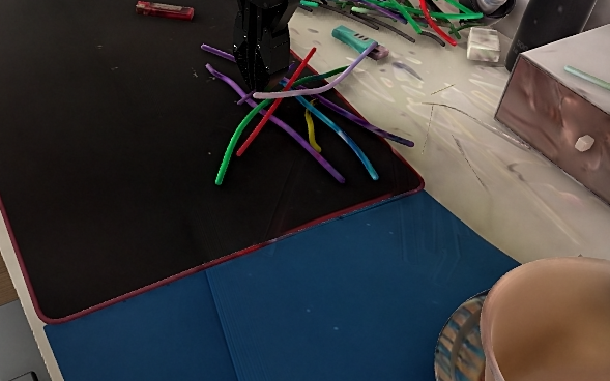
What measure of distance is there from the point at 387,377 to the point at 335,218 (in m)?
0.17

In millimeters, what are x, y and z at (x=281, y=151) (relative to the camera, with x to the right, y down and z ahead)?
(-26, -41, 667)

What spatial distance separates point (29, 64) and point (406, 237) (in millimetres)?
497

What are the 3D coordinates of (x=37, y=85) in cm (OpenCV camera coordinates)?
(-31.6, -12.5, 71.4)

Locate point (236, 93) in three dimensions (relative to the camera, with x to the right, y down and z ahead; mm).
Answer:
(-81, -114, 734)

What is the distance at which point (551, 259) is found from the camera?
1.493 feet

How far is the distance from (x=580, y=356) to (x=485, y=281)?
0.10 metres

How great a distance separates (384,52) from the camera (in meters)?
0.83

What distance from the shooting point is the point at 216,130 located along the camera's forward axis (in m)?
0.68

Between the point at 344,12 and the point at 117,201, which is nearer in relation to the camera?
the point at 117,201

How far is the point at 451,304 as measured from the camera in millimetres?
542

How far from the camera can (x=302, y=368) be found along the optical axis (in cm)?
48.2

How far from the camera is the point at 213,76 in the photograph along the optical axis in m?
0.76

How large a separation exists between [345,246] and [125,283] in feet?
0.66

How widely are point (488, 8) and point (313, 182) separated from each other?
0.39 m

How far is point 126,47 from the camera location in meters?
0.79

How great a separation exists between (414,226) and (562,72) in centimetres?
22.7

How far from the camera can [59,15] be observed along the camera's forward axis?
833mm

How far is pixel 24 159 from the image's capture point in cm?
62.2
